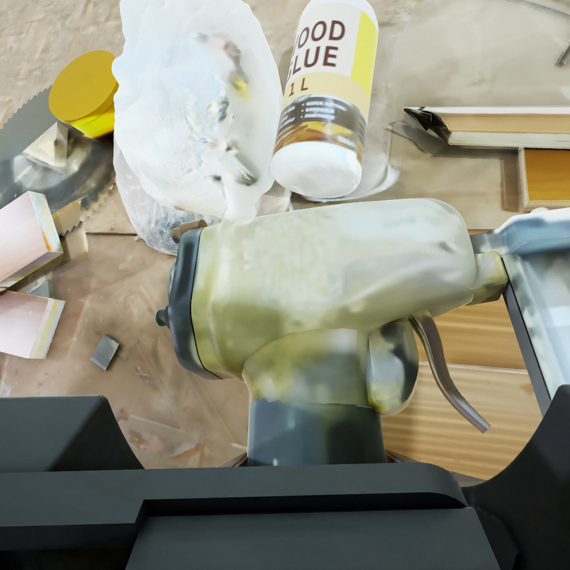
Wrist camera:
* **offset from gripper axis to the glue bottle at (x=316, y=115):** Right by 9 millimetres, then up by 113 millimetres.
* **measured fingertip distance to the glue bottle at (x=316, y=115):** 240 millimetres.
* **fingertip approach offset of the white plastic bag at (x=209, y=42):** 185 millimetres.
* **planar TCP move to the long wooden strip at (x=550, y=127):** Right by 182 millimetres, then up by 105 millimetres.
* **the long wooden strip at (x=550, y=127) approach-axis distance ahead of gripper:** 193 millimetres.
